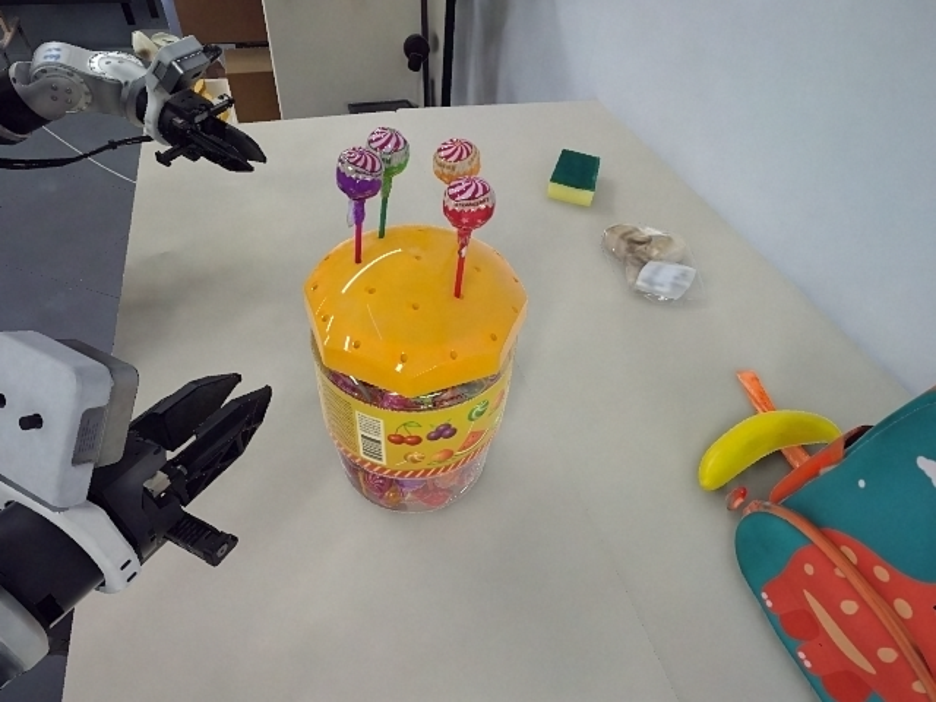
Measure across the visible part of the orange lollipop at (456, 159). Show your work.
Actual size ≈ 2.8 cm
Endpoints: (432, 167), (479, 152)
Apparent size = √((479 - 432)² + (167 - 152)²) = 49 px
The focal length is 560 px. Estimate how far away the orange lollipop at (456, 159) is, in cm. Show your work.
Depth = focal length · actual size / apparent size = 560 · 2.8 / 49 = 32.0 cm
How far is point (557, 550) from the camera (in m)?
0.469
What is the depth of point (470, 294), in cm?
34.8
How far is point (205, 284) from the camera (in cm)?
65.7
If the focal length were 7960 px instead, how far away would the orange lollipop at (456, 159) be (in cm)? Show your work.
Depth = focal length · actual size / apparent size = 7960 · 2.8 / 49 = 454.9 cm
